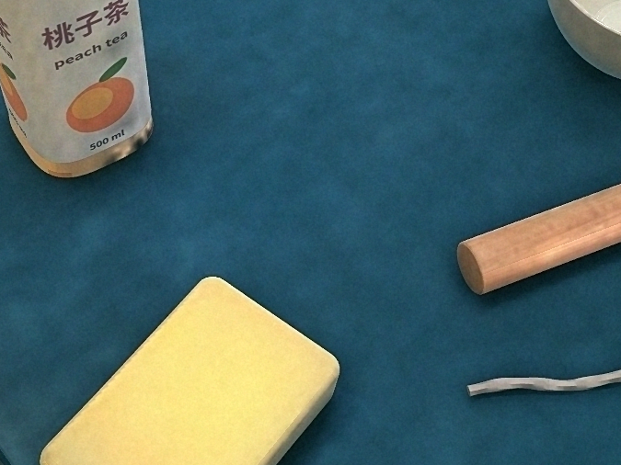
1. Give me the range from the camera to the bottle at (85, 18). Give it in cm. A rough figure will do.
48 cm.
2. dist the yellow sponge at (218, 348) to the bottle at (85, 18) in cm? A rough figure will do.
15 cm.
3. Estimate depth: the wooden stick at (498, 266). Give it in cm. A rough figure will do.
52 cm.
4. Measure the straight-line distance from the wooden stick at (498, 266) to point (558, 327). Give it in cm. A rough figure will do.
4 cm.
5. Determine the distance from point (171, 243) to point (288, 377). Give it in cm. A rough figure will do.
10 cm.
